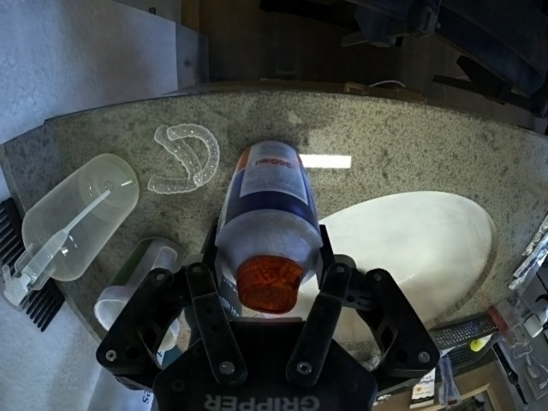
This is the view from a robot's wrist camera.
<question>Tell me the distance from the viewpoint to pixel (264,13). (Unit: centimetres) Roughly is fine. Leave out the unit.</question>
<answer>85</answer>
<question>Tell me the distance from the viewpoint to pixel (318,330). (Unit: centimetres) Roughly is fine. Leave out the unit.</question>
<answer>9</answer>
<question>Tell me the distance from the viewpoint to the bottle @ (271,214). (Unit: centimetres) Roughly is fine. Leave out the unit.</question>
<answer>13</answer>
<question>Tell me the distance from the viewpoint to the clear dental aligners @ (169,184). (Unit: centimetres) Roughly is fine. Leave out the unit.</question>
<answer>25</answer>
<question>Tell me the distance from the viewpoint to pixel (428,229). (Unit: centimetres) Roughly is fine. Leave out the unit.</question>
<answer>45</answer>
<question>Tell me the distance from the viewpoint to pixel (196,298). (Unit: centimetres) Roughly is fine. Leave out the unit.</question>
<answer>10</answer>
